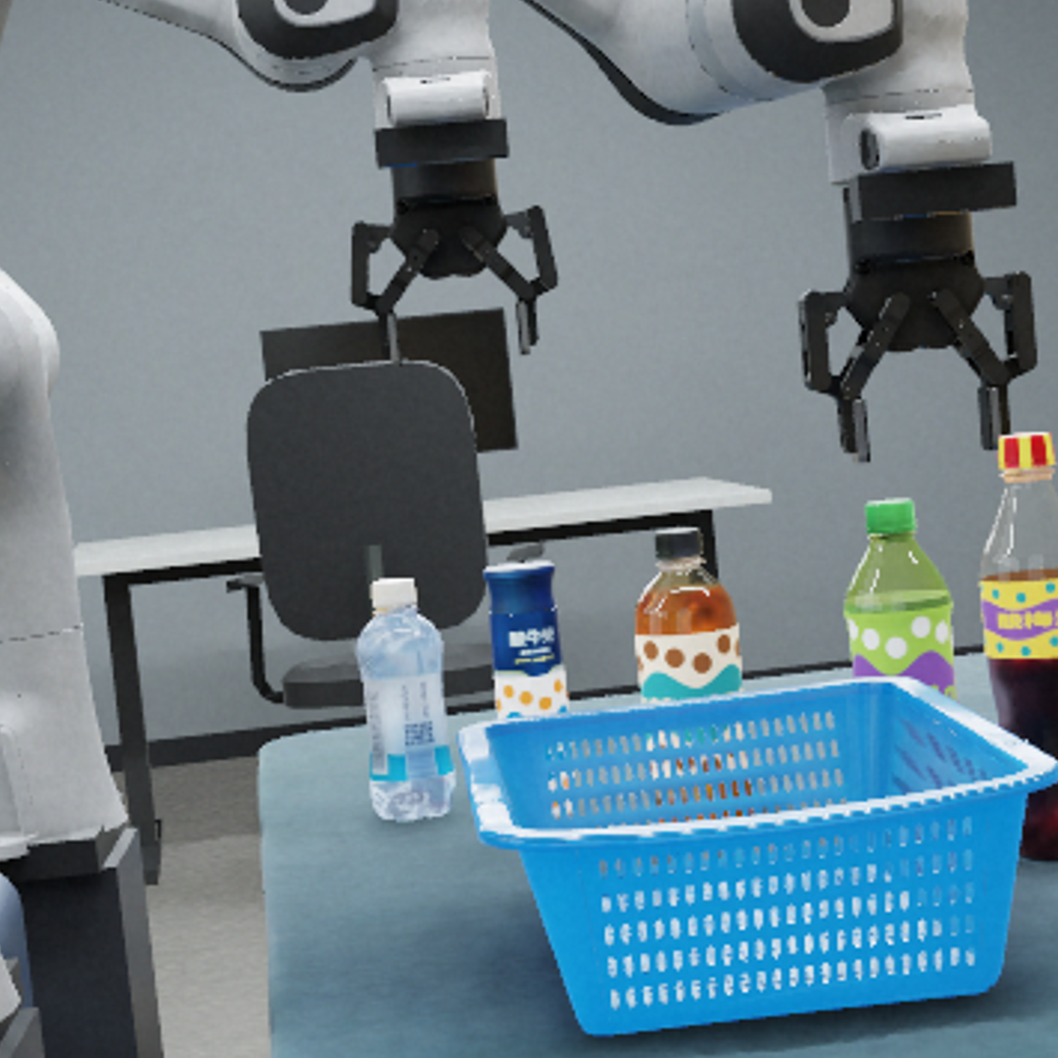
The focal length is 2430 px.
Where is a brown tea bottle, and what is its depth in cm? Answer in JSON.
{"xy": [698, 621], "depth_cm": 150.6}
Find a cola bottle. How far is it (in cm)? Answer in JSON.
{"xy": [1026, 552], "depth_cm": 135.1}
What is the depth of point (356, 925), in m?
1.389
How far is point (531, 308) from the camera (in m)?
1.731
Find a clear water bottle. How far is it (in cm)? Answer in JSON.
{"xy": [400, 707], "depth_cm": 168.0}
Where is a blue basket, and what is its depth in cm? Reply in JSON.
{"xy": [925, 758], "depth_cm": 131.0}
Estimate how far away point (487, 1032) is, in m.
1.143
